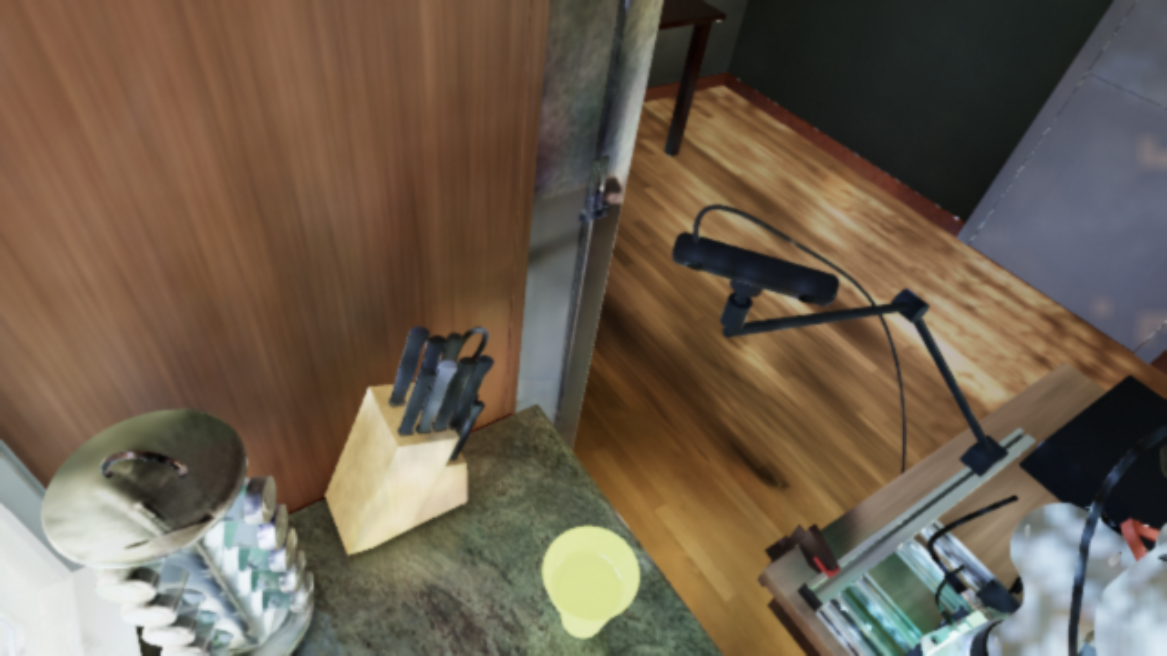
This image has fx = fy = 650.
How wide does the yellow bowl measure?
Something like 11.6 cm.

what's the real distance the silver spice rack at <186, 478> to the wooden knife block at <365, 481>
That's roughly 27.0 cm.

The yellow bowl and the spice jar at <135, 580>: which of them is farther from the lens?
The yellow bowl is farther.

